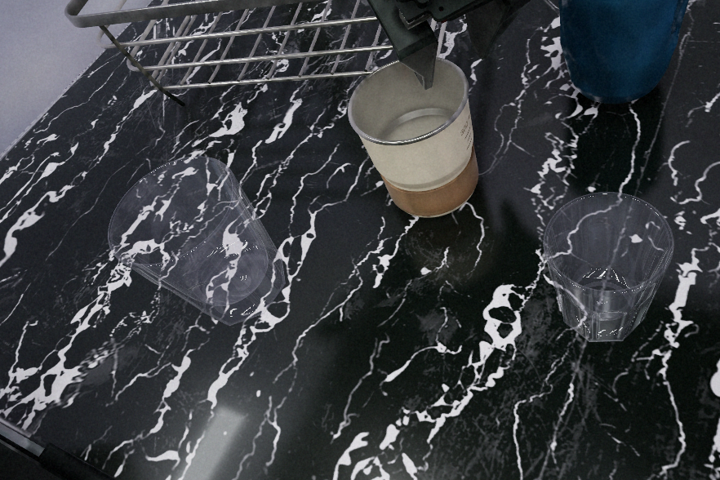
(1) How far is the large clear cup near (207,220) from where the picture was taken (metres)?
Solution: ~0.404 meters.
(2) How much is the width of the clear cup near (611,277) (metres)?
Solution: ~0.060 meters.
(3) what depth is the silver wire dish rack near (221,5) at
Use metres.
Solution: ~0.420 meters.
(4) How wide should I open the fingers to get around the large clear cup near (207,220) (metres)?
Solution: ~0.077 meters.
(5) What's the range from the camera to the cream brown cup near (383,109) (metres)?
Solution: ~0.401 meters.
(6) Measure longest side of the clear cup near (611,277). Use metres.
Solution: ~0.083 meters.
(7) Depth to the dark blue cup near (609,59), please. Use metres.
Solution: ~0.380 meters.
